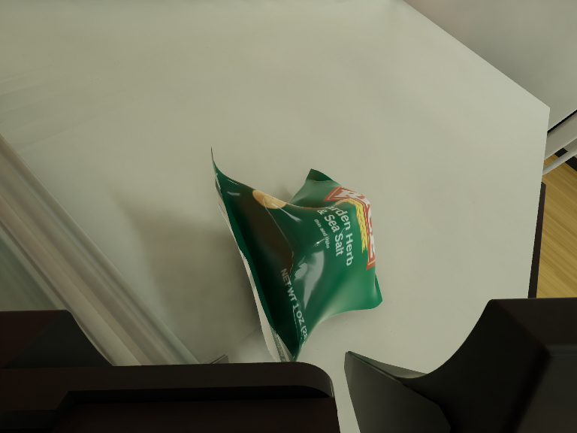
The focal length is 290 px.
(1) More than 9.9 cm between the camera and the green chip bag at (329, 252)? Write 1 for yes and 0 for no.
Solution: 1
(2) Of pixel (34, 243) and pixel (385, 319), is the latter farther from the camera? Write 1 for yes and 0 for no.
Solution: 1
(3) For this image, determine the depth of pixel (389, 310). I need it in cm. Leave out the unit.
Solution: 24.4
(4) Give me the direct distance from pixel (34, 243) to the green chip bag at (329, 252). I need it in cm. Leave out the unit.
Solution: 17.2
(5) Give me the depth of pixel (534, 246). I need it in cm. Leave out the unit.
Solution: 47.8
